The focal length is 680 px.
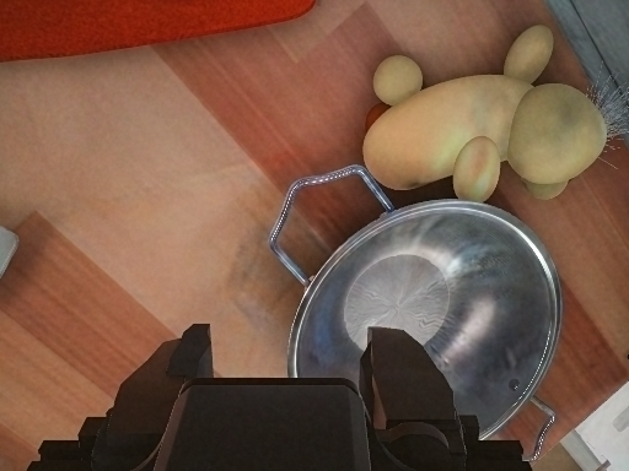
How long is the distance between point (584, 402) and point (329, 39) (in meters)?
0.188

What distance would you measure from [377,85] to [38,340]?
0.133 metres

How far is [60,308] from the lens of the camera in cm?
21.4

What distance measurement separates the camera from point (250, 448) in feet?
0.291

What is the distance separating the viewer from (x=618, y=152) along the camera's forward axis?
254mm

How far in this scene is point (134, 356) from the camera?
226mm

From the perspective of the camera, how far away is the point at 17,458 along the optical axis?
0.226 meters

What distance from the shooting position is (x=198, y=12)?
18.7cm

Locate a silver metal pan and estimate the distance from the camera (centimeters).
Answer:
(485, 355), 25.3 centimeters

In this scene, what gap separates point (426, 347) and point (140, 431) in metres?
0.150

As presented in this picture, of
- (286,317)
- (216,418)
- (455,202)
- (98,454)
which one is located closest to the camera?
(216,418)

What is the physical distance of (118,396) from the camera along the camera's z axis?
137 mm

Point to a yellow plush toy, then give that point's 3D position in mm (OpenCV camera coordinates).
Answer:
(467, 122), at (47, -35, 211)

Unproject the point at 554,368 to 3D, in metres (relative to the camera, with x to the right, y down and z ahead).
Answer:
(0.098, 0.054, 0.278)

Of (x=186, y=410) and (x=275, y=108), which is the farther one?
(x=275, y=108)

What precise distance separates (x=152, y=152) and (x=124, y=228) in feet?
0.084

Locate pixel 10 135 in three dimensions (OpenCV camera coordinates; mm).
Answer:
(-87, -28, 195)

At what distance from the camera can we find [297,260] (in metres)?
0.232

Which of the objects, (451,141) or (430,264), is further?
(430,264)
